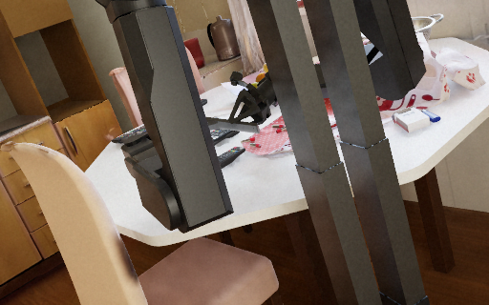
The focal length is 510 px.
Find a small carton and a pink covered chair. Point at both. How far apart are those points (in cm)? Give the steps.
Small carton: at (409, 124), depth ~ 120.5 cm
Pink covered chair: at (78, 242), depth ~ 130.9 cm
Offset in the image plane ~ 86.1 cm
Depth offset = 130.9 - 120.5 = 10.4 cm
Straight-line distance = sqrt(offset in the image plane**2 + depth offset**2) = sqrt(86.1**2 + 10.4**2) = 86.7 cm
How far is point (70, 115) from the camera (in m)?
2.83
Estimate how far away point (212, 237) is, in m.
2.72
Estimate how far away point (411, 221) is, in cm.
227.5
